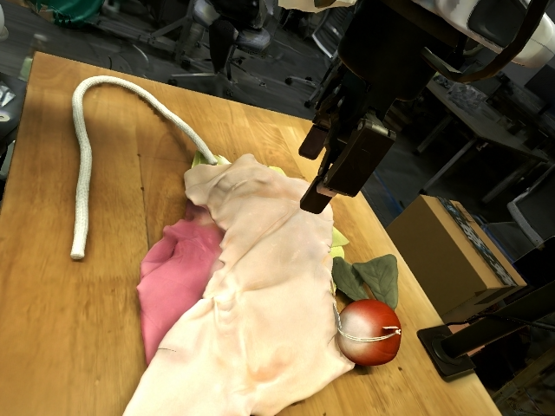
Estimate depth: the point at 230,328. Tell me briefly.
Around 34.1cm.
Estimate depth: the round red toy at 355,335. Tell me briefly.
Around 37.9cm.
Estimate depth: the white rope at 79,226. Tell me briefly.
Around 35.8cm.
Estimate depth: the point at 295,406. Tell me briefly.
Around 35.0cm.
